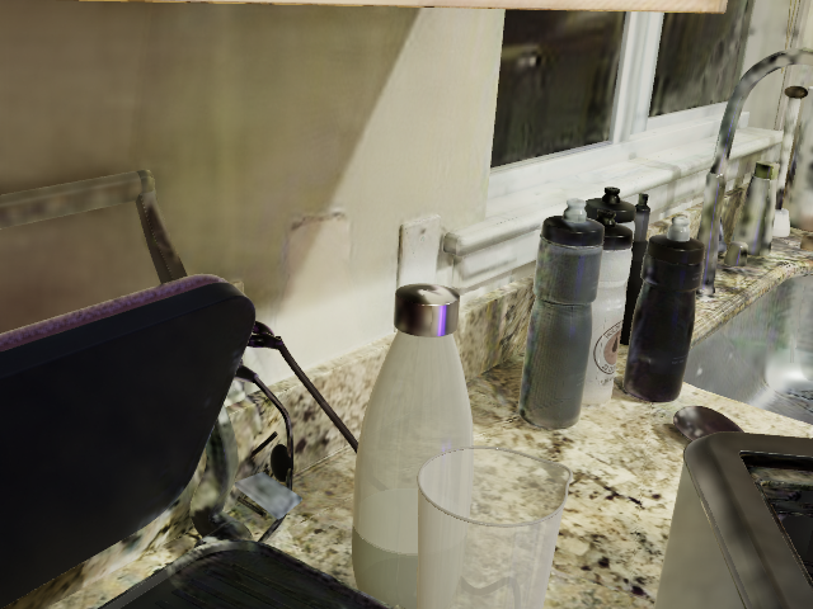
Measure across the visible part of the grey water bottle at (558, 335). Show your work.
True span ≈ 7.0 cm
Edge pixels: (527, 331), (590, 340)
Span in the image = √((590 − 527)² + (340 − 331)²) = 64 px
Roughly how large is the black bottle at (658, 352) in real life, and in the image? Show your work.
True span ≈ 17.8 cm
Edge pixels: (650, 402), (673, 262)
Span in the image = √((673 − 650)² + (402 − 262)²) = 142 px
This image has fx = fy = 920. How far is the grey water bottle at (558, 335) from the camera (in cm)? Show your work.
Depth = focal length × true span / span in the image = 920 × 7.0 / 64 = 100.6 cm
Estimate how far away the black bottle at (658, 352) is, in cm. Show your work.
Depth = focal length × true span / span in the image = 920 × 17.8 / 142 = 115.3 cm
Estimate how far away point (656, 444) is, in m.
1.036
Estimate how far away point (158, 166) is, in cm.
71.7
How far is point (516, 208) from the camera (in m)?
1.202
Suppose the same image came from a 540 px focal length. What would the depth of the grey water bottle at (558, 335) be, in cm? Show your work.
Depth = focal length × true span / span in the image = 540 × 7.0 / 64 = 59.1 cm
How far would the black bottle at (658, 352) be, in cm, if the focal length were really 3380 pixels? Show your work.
Depth = focal length × true span / span in the image = 3380 × 17.8 / 142 = 423.7 cm
